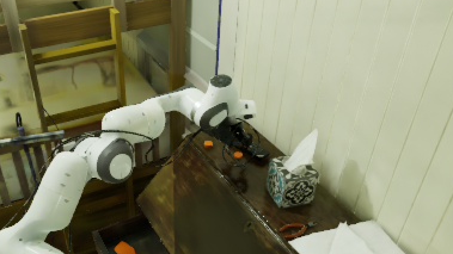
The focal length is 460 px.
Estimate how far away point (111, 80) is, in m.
2.723
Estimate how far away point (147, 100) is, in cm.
137.7
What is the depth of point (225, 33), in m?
1.892
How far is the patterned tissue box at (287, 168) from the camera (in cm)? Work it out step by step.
Real size: about 14.1 cm
Endpoints: (269, 169), (314, 168)
Size in pixels = sqrt((314 - 269)^2 + (169 - 168)^2) = 45 px
Depth = focal length * real size / size in pixels = 460 * 14.1 / 45 = 144.1 cm
